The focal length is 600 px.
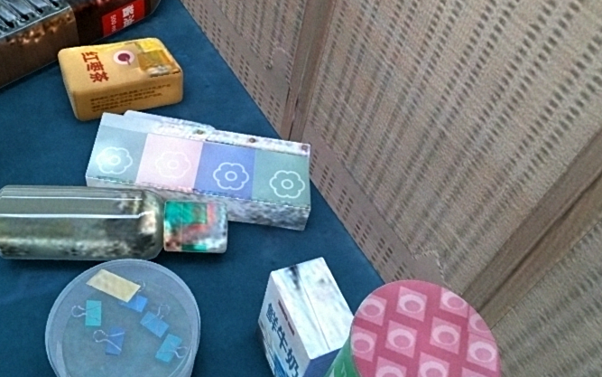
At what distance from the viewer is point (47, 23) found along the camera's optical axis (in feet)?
1.878

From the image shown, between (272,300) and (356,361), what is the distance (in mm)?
142

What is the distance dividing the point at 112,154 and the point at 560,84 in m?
0.439

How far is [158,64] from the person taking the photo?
58.1 cm

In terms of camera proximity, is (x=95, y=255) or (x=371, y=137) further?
(x=371, y=137)

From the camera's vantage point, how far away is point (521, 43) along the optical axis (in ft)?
2.074

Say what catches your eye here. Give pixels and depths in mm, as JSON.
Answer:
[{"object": "amber yellow box", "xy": [129, 73], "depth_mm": 568}, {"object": "dark sauce bottle", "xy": [84, 17], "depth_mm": 601}]

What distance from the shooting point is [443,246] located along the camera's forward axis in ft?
2.843

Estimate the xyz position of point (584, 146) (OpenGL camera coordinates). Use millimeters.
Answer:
(278, 42, -613)

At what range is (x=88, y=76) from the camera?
557 millimetres

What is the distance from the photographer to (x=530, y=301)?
753mm

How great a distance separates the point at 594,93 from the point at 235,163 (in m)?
0.346

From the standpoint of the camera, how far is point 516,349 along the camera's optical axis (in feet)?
2.623

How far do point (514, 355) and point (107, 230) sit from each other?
1.917 feet

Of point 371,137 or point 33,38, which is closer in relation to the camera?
point 33,38

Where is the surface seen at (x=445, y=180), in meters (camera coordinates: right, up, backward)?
(0.190, 0.011, -0.810)

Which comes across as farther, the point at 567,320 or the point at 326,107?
the point at 326,107

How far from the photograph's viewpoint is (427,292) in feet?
0.999
